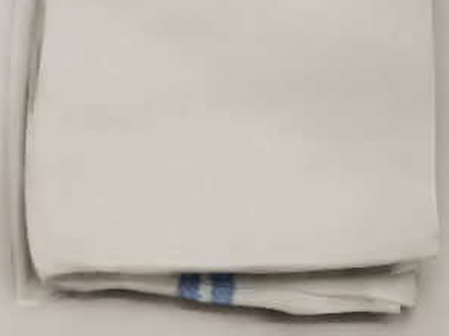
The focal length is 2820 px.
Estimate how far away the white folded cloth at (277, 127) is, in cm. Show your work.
Real size ~ 17.8 cm
Edge pixels: (7, 119), (435, 133)
Apparent size = sqrt((435 - 7)**2 + (133 - 119)**2) = 428 px
Distance from the camera = focal length * real size / apparent size = 2820 * 17.8 / 428 = 117.3 cm
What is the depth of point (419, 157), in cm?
115.4
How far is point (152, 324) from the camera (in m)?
1.169
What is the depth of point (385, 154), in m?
1.158
